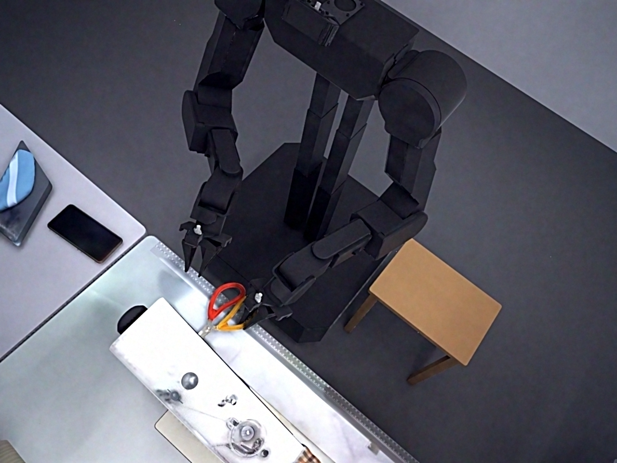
* **farther from camera (the dark grey box near x=24, y=211 vs the white sewing machine near x=200, y=404):** The dark grey box
* **3D distance between the surface at x=156, y=261 and the white sewing machine near x=200, y=404:** 432 mm
* **distance from camera to the black phone near x=83, y=229:** 1091 mm
